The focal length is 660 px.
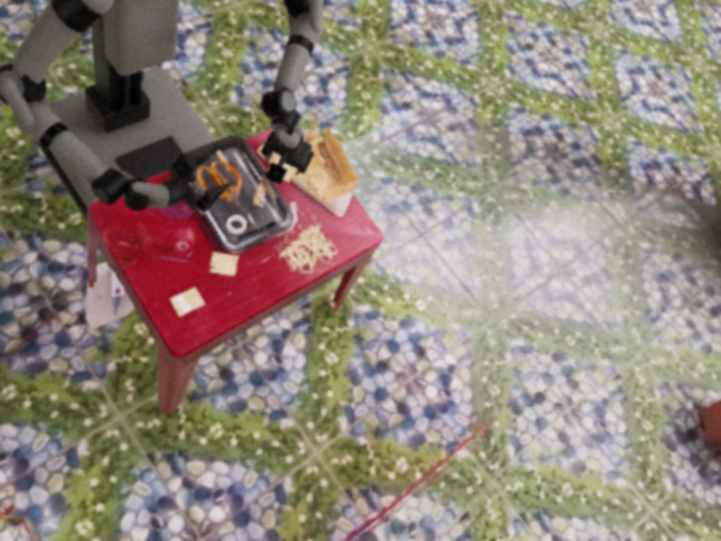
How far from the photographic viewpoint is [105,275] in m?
2.030

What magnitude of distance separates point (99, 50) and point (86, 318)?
778mm

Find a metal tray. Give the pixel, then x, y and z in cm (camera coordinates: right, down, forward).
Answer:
(252, 173), at (-28.9, -25.9, 175.2)

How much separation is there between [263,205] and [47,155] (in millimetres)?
839

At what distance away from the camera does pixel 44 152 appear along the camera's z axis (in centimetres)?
206.9

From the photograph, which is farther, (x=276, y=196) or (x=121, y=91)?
(x=121, y=91)

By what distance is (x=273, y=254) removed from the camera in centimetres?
166.7

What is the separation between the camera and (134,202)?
1.428 meters

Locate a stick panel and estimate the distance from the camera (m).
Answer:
(183,301), 1.541 m

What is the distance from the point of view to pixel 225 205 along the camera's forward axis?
66.29 inches

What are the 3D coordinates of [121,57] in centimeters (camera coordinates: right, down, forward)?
(-59.8, -53.4, 162.7)

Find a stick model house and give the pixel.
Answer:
(333, 191)

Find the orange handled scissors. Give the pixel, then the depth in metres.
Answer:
(234, 199), 1.690 metres

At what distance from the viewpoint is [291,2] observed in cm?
156.1

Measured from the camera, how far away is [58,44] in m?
1.333

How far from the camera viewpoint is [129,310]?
6.568ft

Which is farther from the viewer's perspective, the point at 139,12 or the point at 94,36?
the point at 94,36

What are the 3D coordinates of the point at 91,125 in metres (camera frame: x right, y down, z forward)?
(-0.845, -0.456, 2.035)

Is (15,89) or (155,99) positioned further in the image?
(155,99)

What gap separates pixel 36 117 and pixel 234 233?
51.9 cm

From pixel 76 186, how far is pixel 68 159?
23.85 inches
